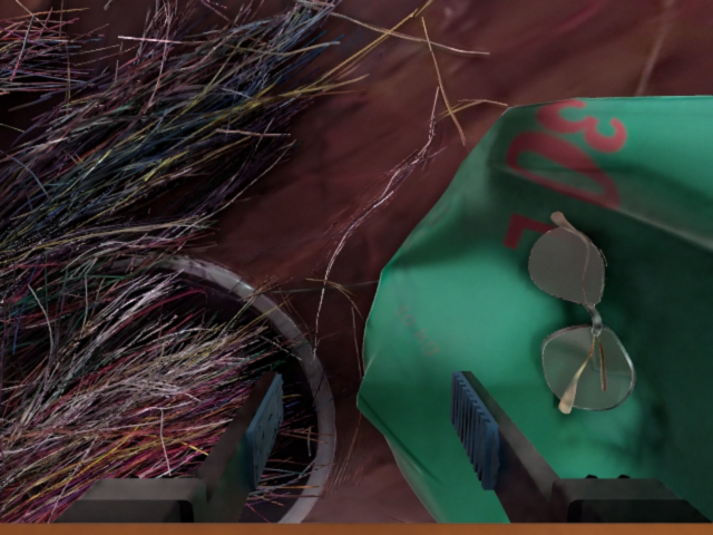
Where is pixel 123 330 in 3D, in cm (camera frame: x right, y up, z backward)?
(-19.8, -5.3, -27.4)

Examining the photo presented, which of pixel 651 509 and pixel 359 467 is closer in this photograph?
pixel 651 509

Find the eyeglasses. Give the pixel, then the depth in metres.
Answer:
[576, 354], 0.200 metres

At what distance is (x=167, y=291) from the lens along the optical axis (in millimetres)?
268

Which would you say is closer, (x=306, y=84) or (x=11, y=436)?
(x=306, y=84)

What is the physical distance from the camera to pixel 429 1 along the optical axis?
0.787 ft

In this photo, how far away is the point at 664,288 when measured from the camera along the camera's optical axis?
18.4 cm

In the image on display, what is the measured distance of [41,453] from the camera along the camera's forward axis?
27.6 centimetres

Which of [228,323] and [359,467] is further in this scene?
[359,467]

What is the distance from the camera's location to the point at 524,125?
0.500 ft

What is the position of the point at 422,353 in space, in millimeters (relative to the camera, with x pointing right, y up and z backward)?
(46, -60, -225)

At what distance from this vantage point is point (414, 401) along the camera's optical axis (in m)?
0.22

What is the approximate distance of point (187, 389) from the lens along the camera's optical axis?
9.82 inches

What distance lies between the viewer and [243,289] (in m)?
0.27

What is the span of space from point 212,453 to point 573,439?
0.24 meters

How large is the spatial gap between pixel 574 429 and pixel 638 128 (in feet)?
0.66

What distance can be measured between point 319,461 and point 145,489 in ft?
0.84

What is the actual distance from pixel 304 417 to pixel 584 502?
0.806 feet
